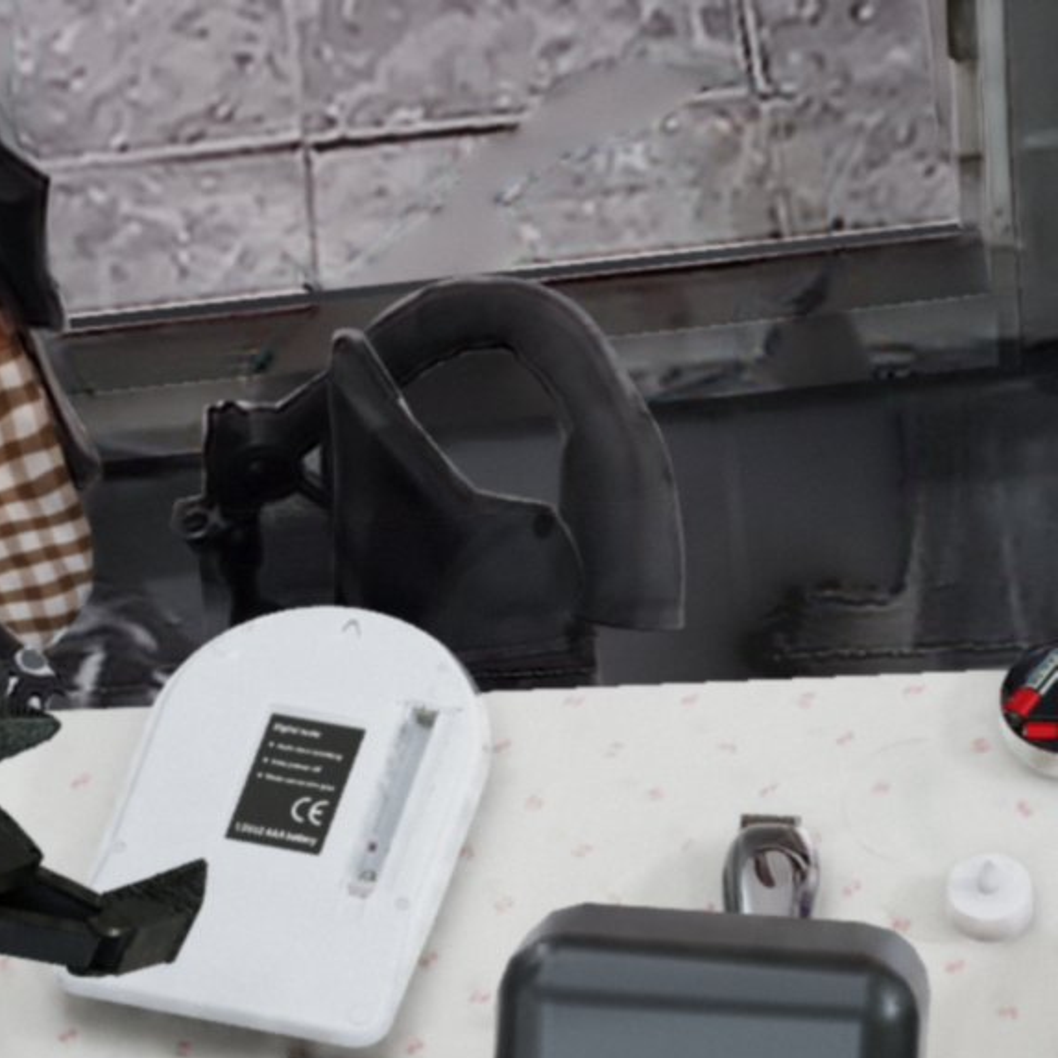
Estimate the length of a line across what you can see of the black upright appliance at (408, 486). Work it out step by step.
Actual span ≈ 26.6 cm
Endpoints: (199, 495), (673, 475)
Span in pixels = sqrt((673 - 199)^2 + (495 - 475)^2) = 474 px
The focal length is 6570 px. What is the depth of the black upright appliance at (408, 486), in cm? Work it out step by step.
Depth = focal length * actual span / span in pixels = 6570 * 26.6 / 474 = 368.7 cm
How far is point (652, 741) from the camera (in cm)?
295.3
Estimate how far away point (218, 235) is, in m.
4.573
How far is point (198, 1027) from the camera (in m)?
2.885
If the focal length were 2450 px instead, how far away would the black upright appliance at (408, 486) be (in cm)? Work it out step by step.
Depth = focal length * actual span / span in pixels = 2450 * 26.6 / 474 = 137.5 cm
